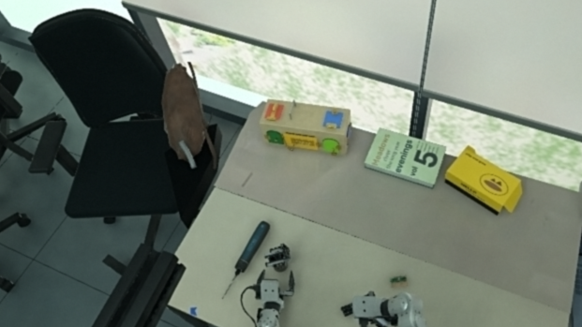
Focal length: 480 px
**How much length does the wooden toy lock box at column 333, row 135 have?
A: 0.2 m
B: 0.1 m
C: 0.3 m**
C

**Would you say the wooden toy lock box at column 333, row 135 is wider than 0.073 m?
A: No
B: Yes**
B

